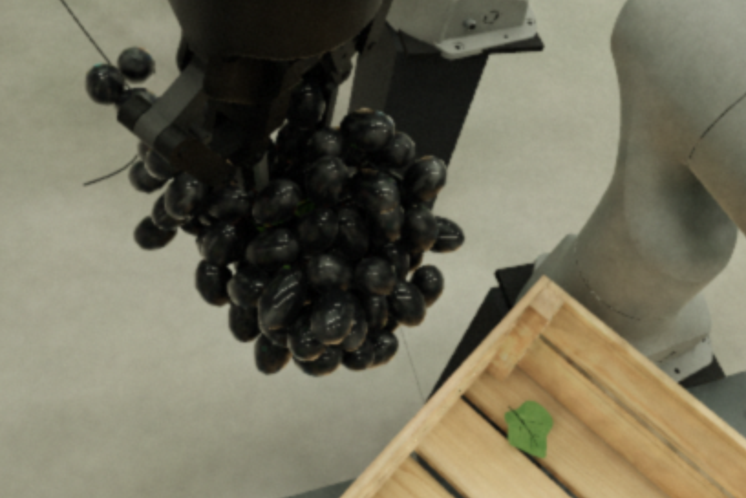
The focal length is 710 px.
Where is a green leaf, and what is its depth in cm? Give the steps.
Pixel: (536, 420)
Edges: (522, 450), (533, 401)
Span in the image = sqrt((533 - 522)**2 + (450 - 401)**2) = 50 px
True span ~ 4.7 cm
Depth = focal length * true span / span in the image = 710 * 4.7 / 50 = 66.7 cm
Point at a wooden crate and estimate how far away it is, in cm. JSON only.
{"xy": [618, 423], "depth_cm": 63.8}
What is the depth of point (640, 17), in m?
0.480
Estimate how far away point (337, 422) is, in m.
1.109
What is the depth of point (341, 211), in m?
0.336
